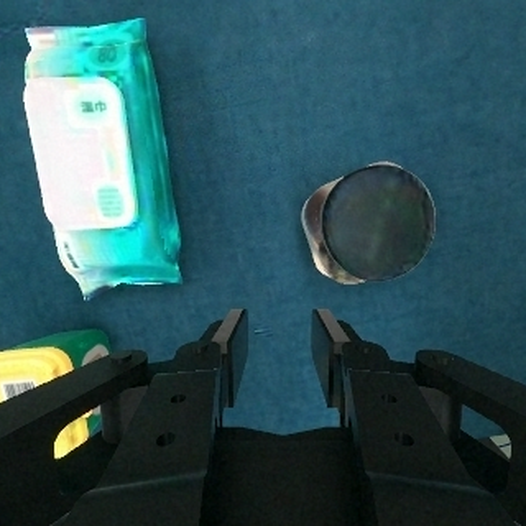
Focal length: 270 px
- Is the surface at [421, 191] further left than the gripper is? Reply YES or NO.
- NO
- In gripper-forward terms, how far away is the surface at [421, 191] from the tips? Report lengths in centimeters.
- 4.6 cm in the pointing direction.
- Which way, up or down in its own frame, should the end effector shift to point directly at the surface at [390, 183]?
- Move up.
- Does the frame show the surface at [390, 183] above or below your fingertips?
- The surface at [390, 183] appears above the fingertips in the frame.
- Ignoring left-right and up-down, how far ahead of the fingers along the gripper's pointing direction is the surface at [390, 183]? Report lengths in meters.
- 0.046 m ahead.
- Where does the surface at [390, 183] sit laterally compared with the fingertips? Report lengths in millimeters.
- Close to 62 mm right.
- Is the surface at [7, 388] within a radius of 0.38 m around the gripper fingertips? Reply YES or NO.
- YES
